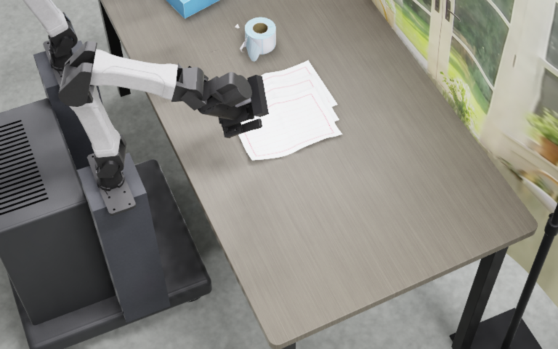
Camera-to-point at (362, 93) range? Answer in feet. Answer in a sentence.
That's 8.1 feet.
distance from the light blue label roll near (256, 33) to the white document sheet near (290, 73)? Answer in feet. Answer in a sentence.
I get 0.5 feet.
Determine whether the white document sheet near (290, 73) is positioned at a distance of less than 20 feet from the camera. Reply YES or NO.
YES.
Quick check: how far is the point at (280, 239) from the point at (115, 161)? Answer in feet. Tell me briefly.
Close to 1.4 feet.
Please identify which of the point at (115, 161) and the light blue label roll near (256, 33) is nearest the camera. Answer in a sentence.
That's the point at (115, 161).
